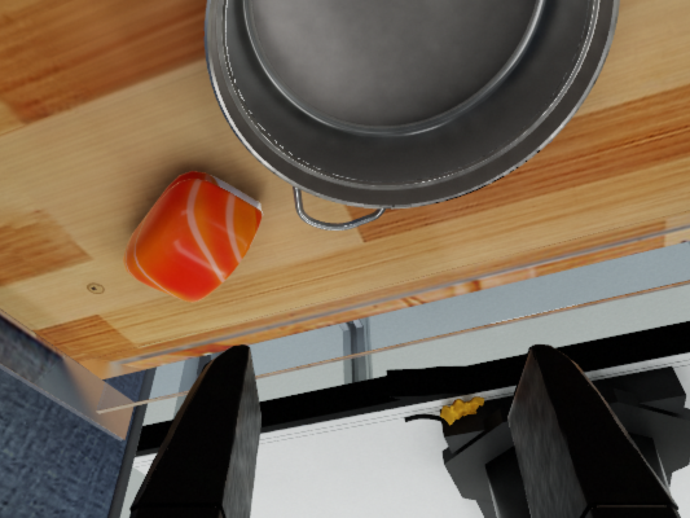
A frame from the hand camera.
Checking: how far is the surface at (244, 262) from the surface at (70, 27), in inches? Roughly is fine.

4 inches

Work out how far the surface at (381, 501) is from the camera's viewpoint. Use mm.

471 millimeters

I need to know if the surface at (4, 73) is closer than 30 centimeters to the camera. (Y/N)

Y

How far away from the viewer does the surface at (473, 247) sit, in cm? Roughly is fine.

24 centimeters

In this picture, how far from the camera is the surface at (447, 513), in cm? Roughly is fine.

49 centimeters

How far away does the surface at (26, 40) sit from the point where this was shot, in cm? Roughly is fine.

17 centimeters

